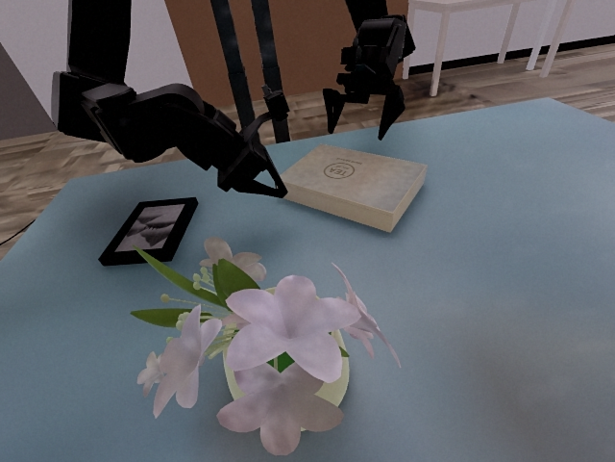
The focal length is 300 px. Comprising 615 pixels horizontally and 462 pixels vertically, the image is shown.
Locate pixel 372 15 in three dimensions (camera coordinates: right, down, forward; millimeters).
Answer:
(162, -537, 752)

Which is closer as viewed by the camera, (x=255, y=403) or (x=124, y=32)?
(x=255, y=403)

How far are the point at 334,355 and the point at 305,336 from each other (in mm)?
25

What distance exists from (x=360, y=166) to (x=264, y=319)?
421mm

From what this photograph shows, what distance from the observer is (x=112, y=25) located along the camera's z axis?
0.528 m

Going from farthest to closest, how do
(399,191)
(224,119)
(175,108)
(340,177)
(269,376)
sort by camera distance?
(340,177) → (399,191) → (224,119) → (175,108) → (269,376)

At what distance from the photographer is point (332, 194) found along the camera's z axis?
48.0cm

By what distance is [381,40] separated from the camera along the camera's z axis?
531 mm

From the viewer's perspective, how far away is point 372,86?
0.526 m

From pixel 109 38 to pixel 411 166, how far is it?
0.581 meters

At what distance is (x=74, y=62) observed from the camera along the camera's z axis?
20.68 inches

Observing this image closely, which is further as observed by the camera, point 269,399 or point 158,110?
point 158,110

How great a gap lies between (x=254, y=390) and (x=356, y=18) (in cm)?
85.4

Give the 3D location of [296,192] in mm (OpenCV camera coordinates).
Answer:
(-19, -66, 525)

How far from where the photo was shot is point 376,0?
0.709 meters

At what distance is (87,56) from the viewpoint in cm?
53.1

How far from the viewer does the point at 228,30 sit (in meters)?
0.745
